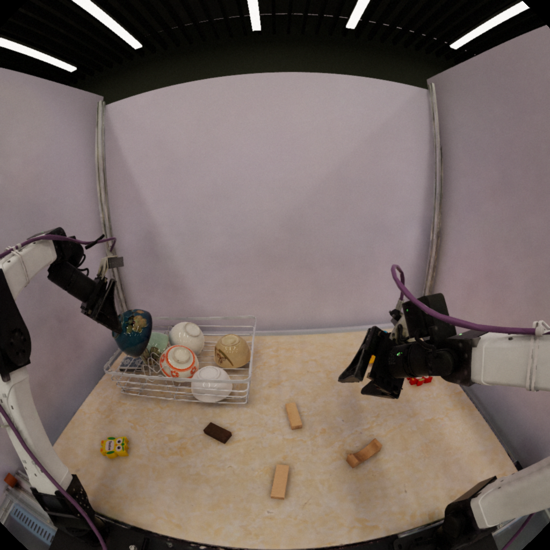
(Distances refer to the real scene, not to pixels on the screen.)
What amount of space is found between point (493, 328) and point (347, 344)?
0.669 metres

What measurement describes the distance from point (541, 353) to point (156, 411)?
758mm

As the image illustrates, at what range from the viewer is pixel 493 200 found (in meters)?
0.486

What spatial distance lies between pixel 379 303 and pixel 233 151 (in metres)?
0.747

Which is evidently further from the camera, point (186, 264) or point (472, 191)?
point (186, 264)

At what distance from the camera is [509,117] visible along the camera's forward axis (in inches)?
13.66

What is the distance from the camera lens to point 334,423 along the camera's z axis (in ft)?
1.720

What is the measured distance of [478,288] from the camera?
1.902ft

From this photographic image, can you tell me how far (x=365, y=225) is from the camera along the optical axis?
0.813 m

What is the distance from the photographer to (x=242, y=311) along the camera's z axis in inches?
36.24

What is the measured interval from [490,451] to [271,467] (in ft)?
1.676

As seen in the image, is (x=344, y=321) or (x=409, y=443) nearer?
(x=409, y=443)

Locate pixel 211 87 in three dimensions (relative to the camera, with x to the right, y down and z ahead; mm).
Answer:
(-206, -611, 658)

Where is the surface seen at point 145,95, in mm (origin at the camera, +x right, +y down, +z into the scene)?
(-453, -626, 654)

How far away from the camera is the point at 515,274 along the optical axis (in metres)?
0.427

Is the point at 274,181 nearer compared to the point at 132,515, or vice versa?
the point at 132,515

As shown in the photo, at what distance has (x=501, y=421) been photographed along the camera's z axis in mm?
404

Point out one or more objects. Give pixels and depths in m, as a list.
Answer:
- light wooden block [280,481]: 0.376 m
- dark blue bowl [134,341]: 0.504 m
- yellow owl block [113,448]: 0.403 m
- brown wooden block [357,459]: 0.405 m
- beige bowl [234,351]: 0.701 m
- white dish rack [241,381]: 0.531 m
